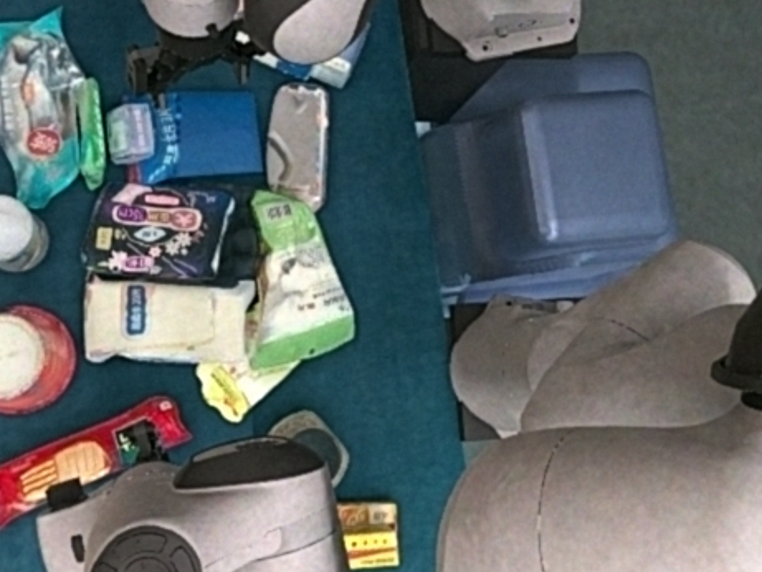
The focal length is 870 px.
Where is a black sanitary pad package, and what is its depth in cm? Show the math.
Location: (166, 219)
Edges: (89, 224), (223, 237)
Apparent size = √((223 - 89)² + (237 - 224)²) = 135 px
Actual size ≈ 15.3 cm
Depth = focal length · actual size / apparent size = 870 · 15.3 / 135 = 98.6 cm
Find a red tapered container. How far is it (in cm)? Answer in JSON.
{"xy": [4, 366], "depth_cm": 89.7}
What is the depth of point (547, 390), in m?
0.73
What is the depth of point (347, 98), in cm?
112.0
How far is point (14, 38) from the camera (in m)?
1.01
